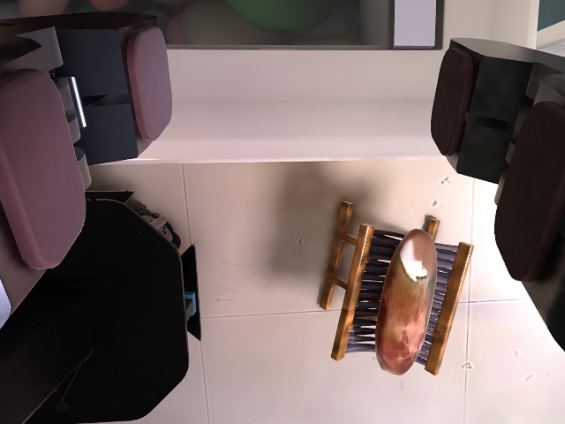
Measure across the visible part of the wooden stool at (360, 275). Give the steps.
Real size ~ 31.7 cm
Endpoints: (342, 358), (371, 225)
Size in the image = sqrt((371 - 342)**2 + (358 - 225)**2) = 136 px
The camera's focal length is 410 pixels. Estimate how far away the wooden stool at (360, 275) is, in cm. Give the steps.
Depth = focal length * real size / size in the image = 410 * 31.7 / 136 = 95.6 cm
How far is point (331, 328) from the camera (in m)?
1.219
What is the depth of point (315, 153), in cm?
27.6
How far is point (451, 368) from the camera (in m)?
1.279
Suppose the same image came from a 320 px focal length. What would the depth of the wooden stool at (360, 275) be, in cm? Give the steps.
Depth = focal length * real size / size in the image = 320 * 31.7 / 136 = 74.6 cm
